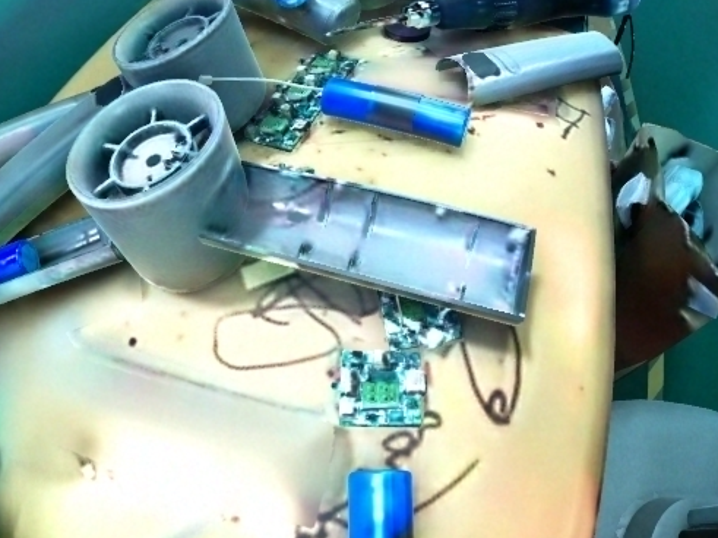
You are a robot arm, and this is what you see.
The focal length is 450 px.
the small green circuit board at x=397, y=380 width - 2.9 centimetres
